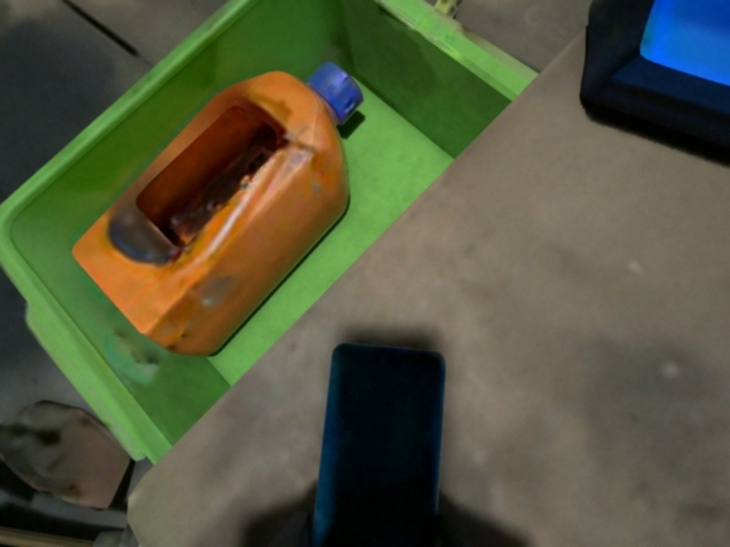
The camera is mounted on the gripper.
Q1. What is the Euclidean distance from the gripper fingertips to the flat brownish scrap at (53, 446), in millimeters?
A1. 333mm

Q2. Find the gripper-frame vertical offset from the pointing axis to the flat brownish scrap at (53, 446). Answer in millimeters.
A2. 134mm down

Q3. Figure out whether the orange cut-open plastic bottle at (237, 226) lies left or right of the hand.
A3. left

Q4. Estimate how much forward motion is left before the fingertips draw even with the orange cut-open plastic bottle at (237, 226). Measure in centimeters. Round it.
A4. 21cm

